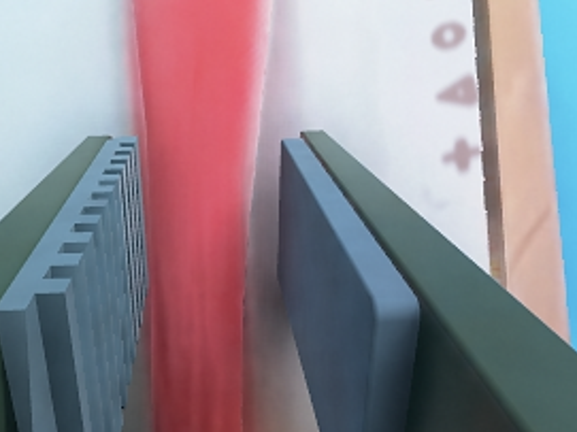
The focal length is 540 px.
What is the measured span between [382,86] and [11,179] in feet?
0.207

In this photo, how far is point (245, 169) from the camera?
0.085 metres

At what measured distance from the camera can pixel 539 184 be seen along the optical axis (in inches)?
3.72

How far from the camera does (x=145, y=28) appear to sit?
86 mm

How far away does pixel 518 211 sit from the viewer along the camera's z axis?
94 mm

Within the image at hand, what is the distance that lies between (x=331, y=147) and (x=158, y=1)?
0.135 ft

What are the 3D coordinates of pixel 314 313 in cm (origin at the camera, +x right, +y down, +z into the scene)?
(0.2, 1.0, 5.7)

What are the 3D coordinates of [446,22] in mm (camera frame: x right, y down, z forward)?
(26, -33, 96)

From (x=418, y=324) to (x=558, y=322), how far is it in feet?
0.216

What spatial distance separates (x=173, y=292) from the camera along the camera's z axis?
0.270 feet

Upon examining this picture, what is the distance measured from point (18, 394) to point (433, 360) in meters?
0.026

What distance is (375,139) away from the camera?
92 millimetres

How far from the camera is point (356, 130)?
9.1cm

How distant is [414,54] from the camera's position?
0.094 meters

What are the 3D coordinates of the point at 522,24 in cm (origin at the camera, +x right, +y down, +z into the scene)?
(3.9, -3.3, 9.7)

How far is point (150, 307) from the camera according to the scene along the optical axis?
8.4 cm
